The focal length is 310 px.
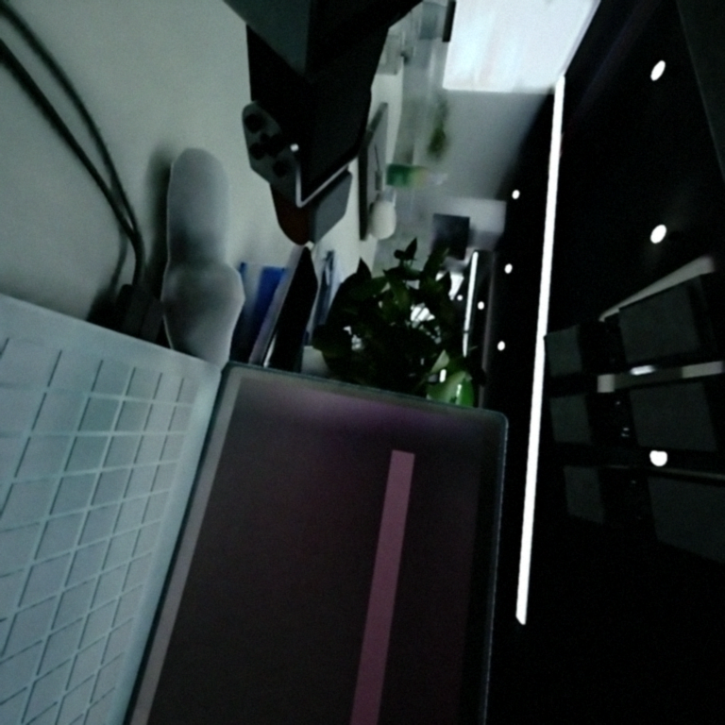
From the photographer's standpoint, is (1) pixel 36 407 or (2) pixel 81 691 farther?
(2) pixel 81 691

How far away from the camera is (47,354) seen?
13.2cm

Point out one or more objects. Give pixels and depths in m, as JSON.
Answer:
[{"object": "black rectangular slab", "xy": [290, 308], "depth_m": 0.304}, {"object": "green drink bottle", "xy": [402, 179], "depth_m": 1.168}, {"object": "green potted plant", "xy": [391, 343], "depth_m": 0.369}, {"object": "black cable adapter", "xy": [135, 317], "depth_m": 0.180}]

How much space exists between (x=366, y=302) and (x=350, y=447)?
0.223 meters

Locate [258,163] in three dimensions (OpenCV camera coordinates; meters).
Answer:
(-0.033, -0.062, 0.098)

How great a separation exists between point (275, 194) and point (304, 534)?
221 mm

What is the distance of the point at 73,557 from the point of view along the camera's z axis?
0.155 meters

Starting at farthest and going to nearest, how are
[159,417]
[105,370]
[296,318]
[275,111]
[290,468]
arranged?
[296,318], [290,468], [159,417], [105,370], [275,111]

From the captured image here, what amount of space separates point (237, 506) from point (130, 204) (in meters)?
0.209

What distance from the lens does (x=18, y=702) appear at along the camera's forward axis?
14.0 cm

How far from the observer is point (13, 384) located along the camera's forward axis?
124 mm

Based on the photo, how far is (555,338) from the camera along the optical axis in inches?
7.39

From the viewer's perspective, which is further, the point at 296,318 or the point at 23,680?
the point at 296,318

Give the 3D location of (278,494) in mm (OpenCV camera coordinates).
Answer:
(-63, 99, 234)

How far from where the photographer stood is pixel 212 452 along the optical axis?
0.779 feet

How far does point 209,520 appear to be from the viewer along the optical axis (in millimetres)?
227

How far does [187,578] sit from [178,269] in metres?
0.213

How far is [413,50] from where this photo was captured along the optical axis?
2.256 feet
